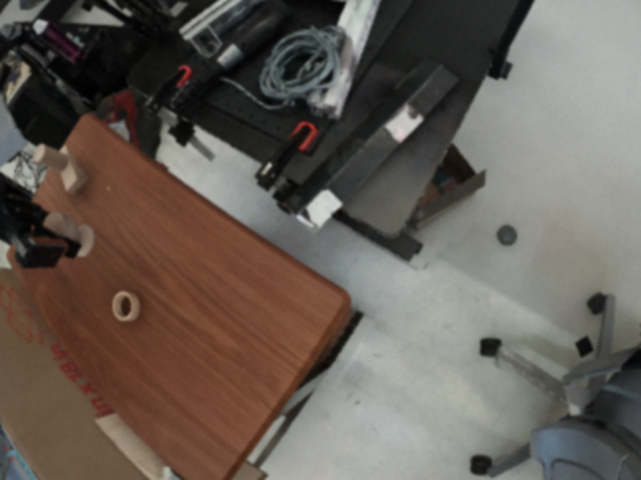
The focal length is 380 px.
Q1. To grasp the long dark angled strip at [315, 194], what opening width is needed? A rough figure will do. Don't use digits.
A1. Six centimetres.

